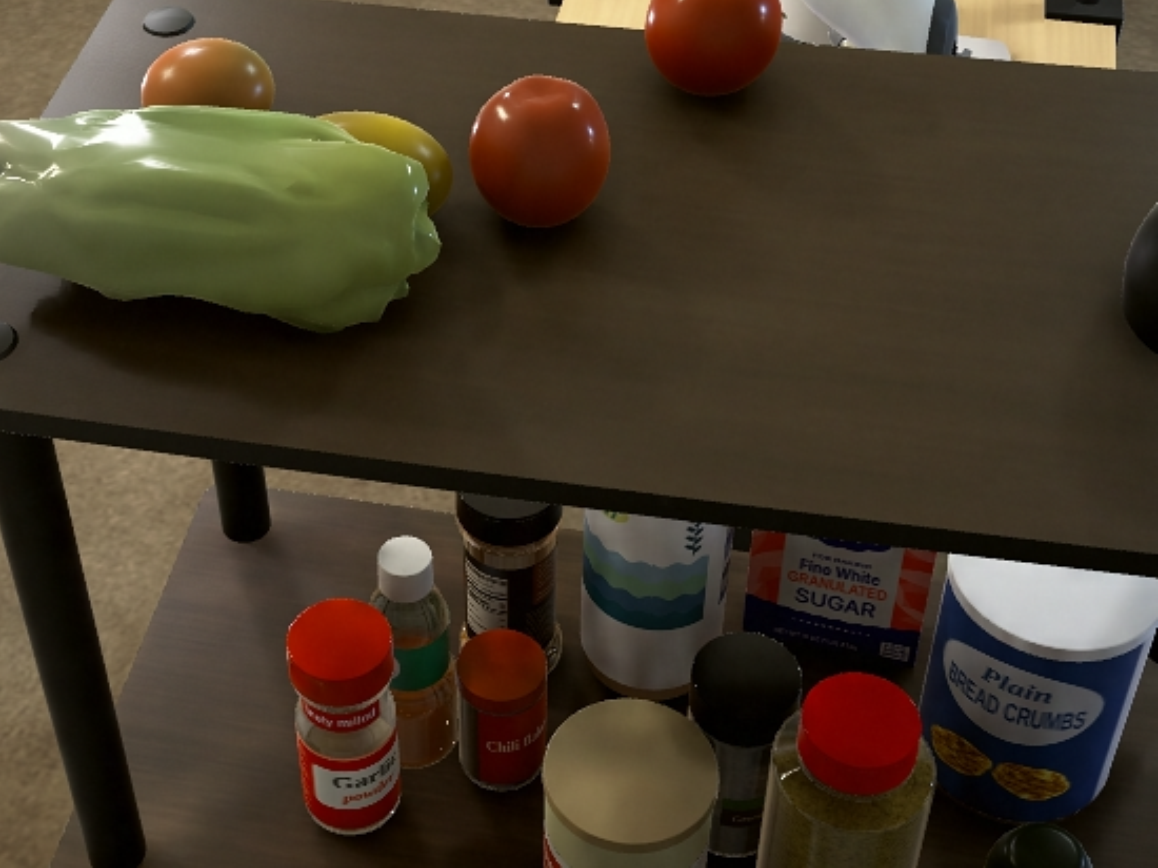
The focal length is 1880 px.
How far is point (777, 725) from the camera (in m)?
0.874
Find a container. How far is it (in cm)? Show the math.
Position in the image: (1066, 738)
Opposite edges: (922, 685), (1119, 739)
Size in the image = √((1119 - 922)² + (739 - 685)²) = 204 px
True size ≈ 9.8 cm
Depth = focal length · true size / size in the image = 1880 · 9.8 / 204 = 90.3 cm
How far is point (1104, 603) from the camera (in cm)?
88.0
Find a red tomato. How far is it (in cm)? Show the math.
Position in the image: (695, 5)
Opposite edges: (644, 25), (782, 25)
Size in the image = 782 - 644 = 138 px
True size ≈ 6.0 cm
Depth = focal length · true size / size in the image = 1880 · 6.0 / 138 = 81.7 cm
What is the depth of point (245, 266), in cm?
68.8
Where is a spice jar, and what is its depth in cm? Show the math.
Position in the image: (847, 784)
Opposite edges: (768, 764), (934, 786)
Size in the image = √((934 - 768)² + (786 - 764)²) = 167 px
True size ≈ 7.3 cm
Depth = focal length · true size / size in the image = 1880 · 7.3 / 167 = 82.2 cm
